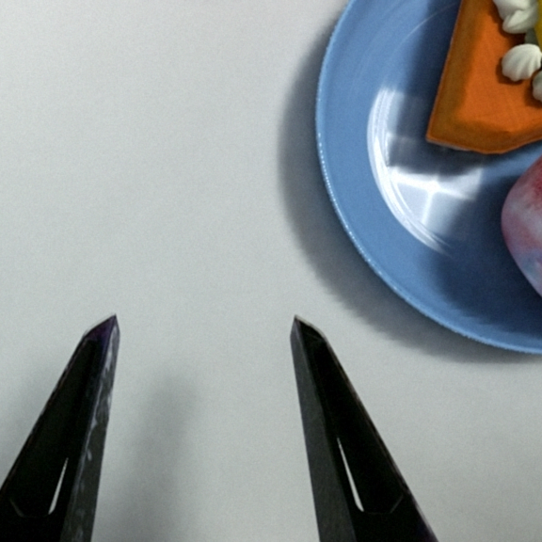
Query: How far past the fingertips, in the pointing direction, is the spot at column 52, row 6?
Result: approx. 6.9 inches
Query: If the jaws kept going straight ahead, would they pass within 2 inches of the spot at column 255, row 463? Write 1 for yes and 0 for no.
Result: 0
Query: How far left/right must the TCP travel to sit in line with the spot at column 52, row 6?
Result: left: 3.0 inches
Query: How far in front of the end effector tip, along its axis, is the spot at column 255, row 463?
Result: approx. 0.5 inches
